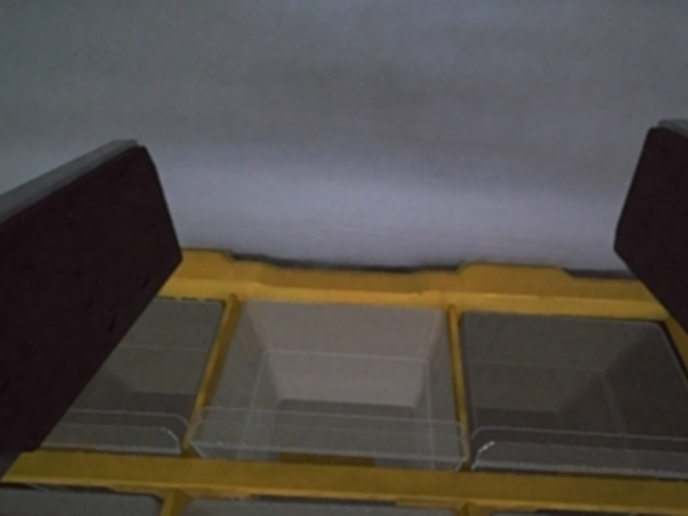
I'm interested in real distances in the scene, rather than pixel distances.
Can you estimate how far pixel 648,95 is from pixel 118,25? A rough figure will do. Answer: Approximately 20 cm
What distance separates pixel 118,25 from the camera? A rough figure will do. Answer: Approximately 15 cm
Estimate the distance between the camera and pixel 648,95. A rough figure will do. Answer: Approximately 15 cm
Please compute the straight-line distance between pixel 478,92 and pixel 340,126. A rough figure will do. Answer: Approximately 6 cm
Range to pixel 478,92? A rough figure will do. Answer: Approximately 16 cm
Which lies at the greater depth: pixel 300,27 or pixel 340,126? Answer: Pixel 340,126
Compute the depth of pixel 604,479 in camera coordinates. A rough figure will do. Answer: Approximately 16 cm
Guess how far pixel 561,129 is from the lens. A rough figure will do. Answer: Approximately 17 cm
